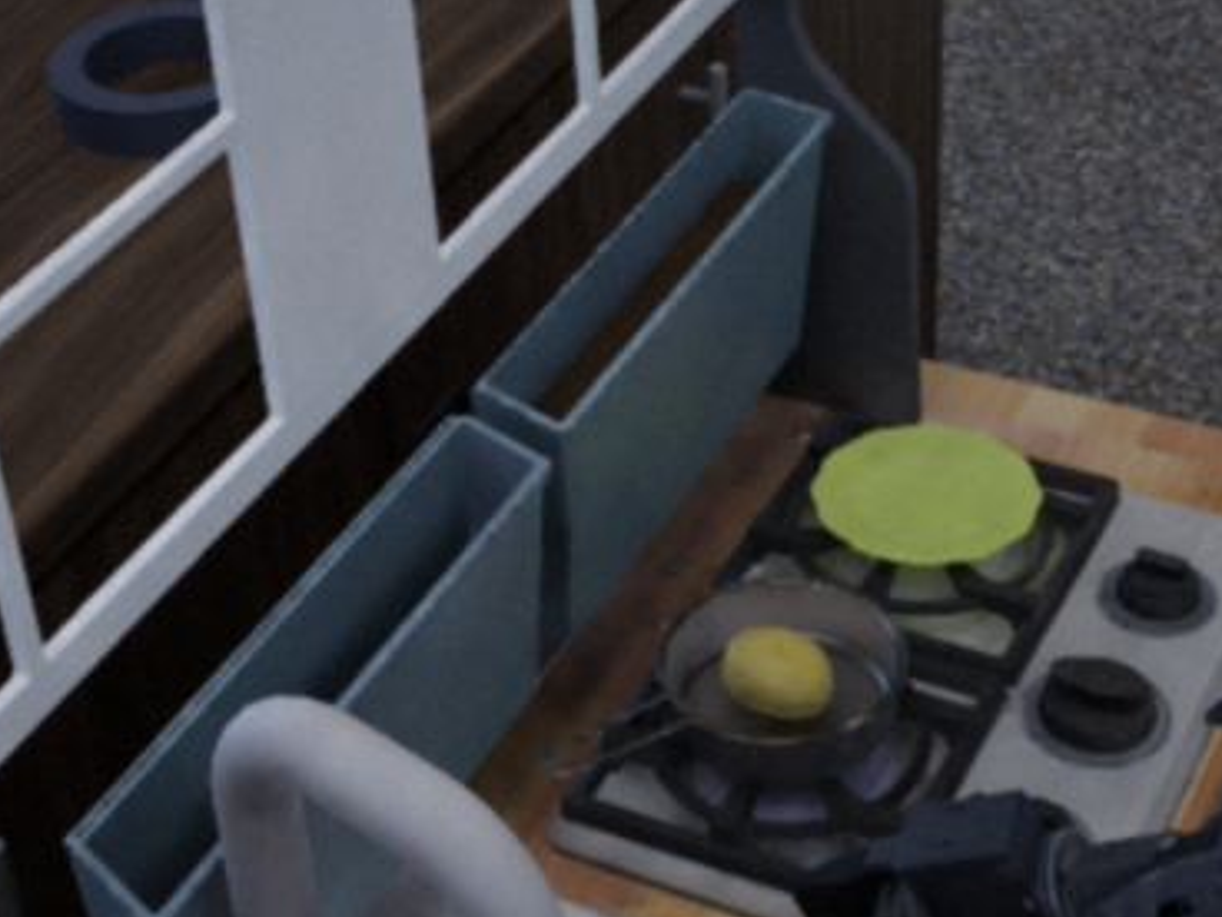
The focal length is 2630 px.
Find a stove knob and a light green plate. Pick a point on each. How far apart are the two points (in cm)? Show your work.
Stove knob: pixel (1117, 719), depth ≈ 103.5 cm
Light green plate: pixel (898, 493), depth ≈ 113.8 cm
Difference across the image ≈ 11.3 cm
Depth difference = 113.8 - 103.5 = 10.3 cm
Straight-line distance = sqrt(difference across the image^2 + depth difference^2) = sqrt(11.3^2 + 10.3^2) = 15.3 cm
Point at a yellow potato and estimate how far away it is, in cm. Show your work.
Pixel: (801, 679)
Edge pixels: (721, 672), (829, 672)
Apparent size = 829 - 721 = 108 px
Physical size ≈ 4.2 cm
Distance = focal length * physical size / apparent size = 2630 * 4.2 / 108 = 102.3 cm
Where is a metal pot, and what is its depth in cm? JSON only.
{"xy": [695, 712], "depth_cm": 104.1}
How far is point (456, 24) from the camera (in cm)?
127.6
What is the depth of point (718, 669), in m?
1.061
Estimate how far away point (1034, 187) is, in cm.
239.9
